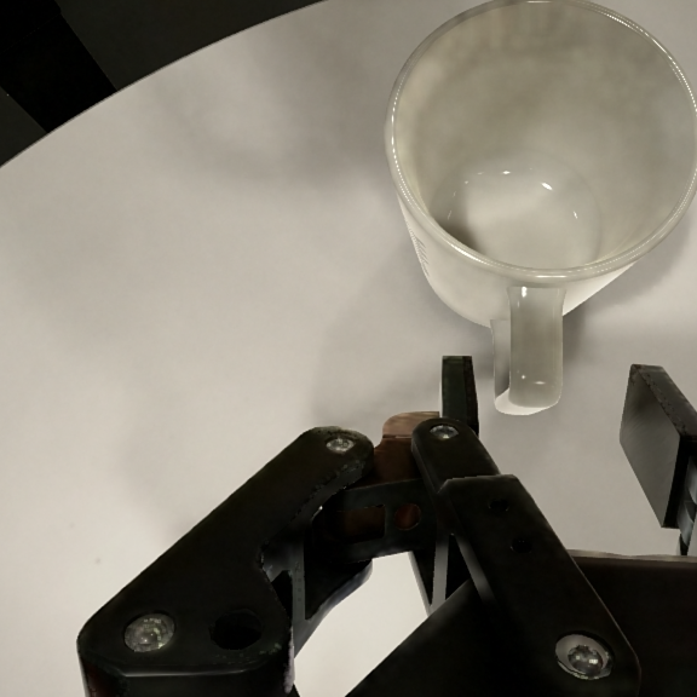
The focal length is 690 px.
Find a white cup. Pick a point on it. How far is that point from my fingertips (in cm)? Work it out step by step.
Where the fingertips would meet: at (545, 393), depth ≈ 17.2 cm
White cup: at (493, 191), depth ≈ 28.6 cm
Forward = object depth - fingertip depth = 28.6 - 17.2 = 11.4 cm
Right of the fingertips ≈ 0.0 cm
Down from the fingertips ≈ -7.6 cm
Straight-line distance = sqrt(forward^2 + right^2 + down^2) = sqrt(11.4^2 + 0.0^2 + (-7.6)^2) = 13.7 cm
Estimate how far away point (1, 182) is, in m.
0.300
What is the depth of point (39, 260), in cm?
29.1
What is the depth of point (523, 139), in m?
0.273
